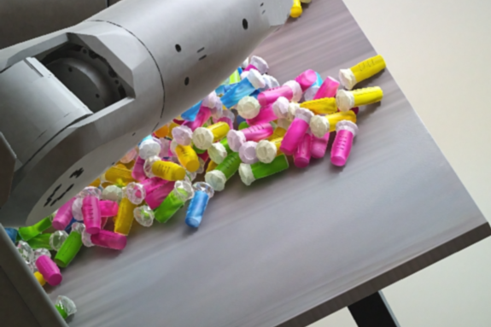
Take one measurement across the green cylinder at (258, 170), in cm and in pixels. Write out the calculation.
Physical span ≈ 5.6 cm
Endpoints: (240, 175), (288, 164)
Span in pixels = √((288 - 240)² + (175 - 164)²) = 49 px
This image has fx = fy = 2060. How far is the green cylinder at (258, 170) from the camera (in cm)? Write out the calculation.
Distance from the camera = focal length × physical span / span in pixels = 2060 × 5.6 / 49 = 235.4 cm
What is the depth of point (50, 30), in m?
2.075
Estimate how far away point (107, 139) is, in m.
1.664
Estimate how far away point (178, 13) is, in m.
1.801
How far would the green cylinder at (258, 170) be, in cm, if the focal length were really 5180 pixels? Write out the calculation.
Distance from the camera = focal length × physical span / span in pixels = 5180 × 5.6 / 49 = 592.0 cm
